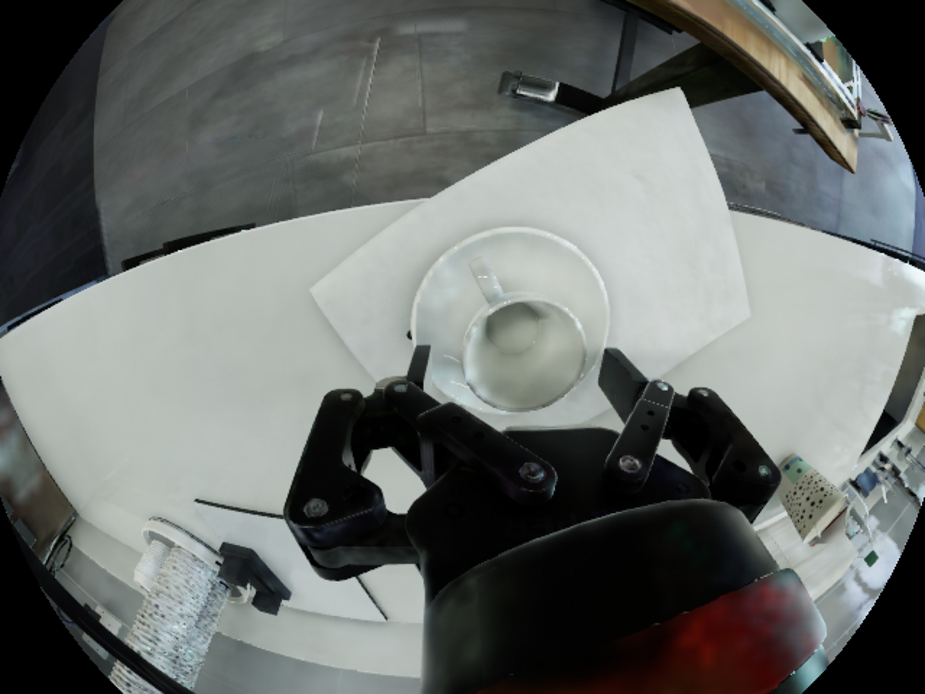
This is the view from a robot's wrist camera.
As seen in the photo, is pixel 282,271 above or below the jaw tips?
above
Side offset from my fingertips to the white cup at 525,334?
right: 0.4 inches
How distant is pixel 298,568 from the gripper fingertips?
16.4 inches
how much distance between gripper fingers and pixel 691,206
6.3 inches
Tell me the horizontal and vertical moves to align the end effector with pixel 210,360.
left: 9.2 inches; down: 1.1 inches
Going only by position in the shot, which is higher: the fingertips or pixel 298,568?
the fingertips
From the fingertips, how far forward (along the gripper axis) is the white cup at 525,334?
1.2 inches
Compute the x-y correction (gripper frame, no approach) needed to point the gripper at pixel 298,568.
left: 9.7 inches; down: 13.2 inches
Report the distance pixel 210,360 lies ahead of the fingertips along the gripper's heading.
1.7 inches
